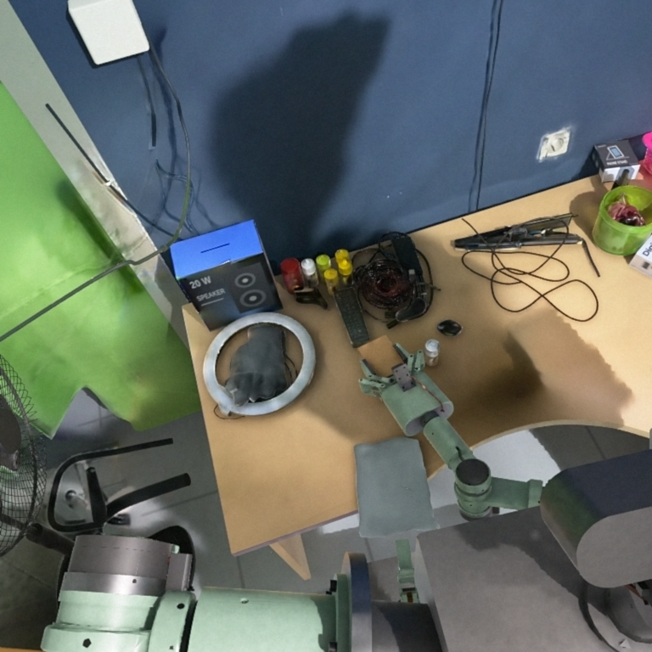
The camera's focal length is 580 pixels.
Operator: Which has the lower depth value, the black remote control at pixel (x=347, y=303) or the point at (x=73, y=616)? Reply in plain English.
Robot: The point at (x=73, y=616) is nearer.
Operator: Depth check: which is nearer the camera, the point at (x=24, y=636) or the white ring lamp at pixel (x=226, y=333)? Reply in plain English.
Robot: Should be the white ring lamp at pixel (x=226, y=333).
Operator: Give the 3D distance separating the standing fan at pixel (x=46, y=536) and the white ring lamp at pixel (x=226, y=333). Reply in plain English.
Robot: The distance is about 0.64 meters.
